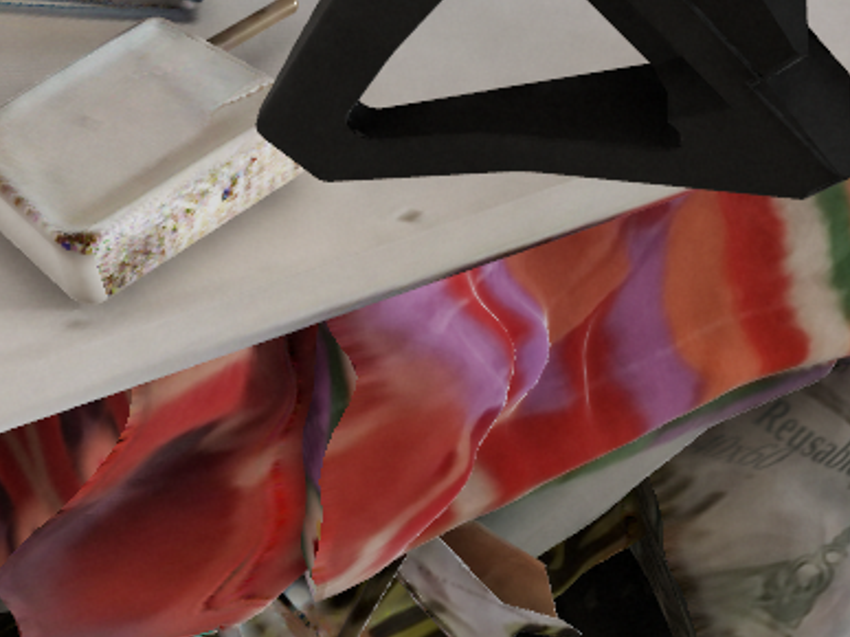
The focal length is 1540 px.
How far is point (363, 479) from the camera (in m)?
0.44
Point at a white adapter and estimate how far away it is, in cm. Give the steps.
Position in the image: (115, 121)
Edge pixels: (3, 232), (263, 72)
Size in pixels = sqrt((263 - 3)^2 + (232 - 72)^2) = 305 px
Real size ≈ 6.2 cm
Depth = focal length * real size / size in pixels = 1540 * 6.2 / 305 = 31.3 cm
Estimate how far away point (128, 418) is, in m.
0.42
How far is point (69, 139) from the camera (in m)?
0.31
